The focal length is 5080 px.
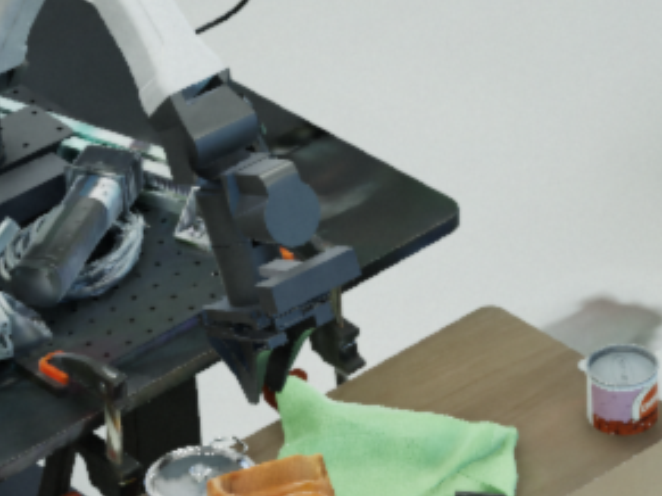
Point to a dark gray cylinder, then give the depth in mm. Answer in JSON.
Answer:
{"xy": [85, 205], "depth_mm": 4633}

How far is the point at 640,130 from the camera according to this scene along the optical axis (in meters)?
6.251

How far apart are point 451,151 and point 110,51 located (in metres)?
1.303

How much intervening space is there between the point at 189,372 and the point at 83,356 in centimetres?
11.1

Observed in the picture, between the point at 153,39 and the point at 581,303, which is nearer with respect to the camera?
the point at 153,39

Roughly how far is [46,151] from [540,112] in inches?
64.30

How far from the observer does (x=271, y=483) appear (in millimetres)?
4205

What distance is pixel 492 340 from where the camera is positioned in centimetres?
465.9

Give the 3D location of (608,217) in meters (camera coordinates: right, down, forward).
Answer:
(0.333, -0.037, 6.095)

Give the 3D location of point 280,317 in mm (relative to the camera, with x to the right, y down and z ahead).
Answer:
(-43, 59, 4364)

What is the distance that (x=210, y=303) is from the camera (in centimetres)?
459.8

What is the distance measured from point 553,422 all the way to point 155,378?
1.174 feet

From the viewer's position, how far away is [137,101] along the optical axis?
4.913 metres

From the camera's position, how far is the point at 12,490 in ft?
17.857

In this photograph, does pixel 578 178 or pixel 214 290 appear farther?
pixel 578 178

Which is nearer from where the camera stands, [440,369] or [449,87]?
[440,369]

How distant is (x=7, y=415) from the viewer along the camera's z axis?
449.1cm

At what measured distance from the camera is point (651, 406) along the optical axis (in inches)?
177.90
